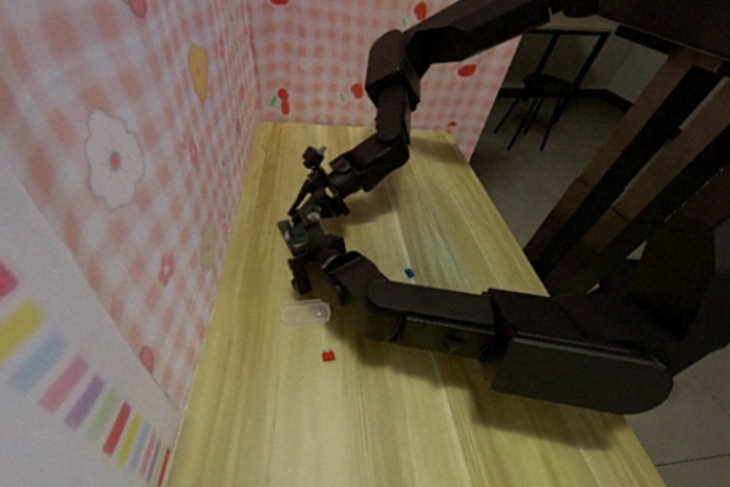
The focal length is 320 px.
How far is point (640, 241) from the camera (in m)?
0.60
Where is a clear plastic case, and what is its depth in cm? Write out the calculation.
Pixel: (292, 318)
Endpoints: (282, 315), (330, 310)
Apparent size = √((330 − 282)² + (315 − 310)²) = 48 px
Real size ≈ 7.9 cm
Distance = focal length × real size / apparent size = 320 × 7.9 / 48 = 52.7 cm
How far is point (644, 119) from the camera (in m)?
0.53
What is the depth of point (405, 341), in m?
0.40
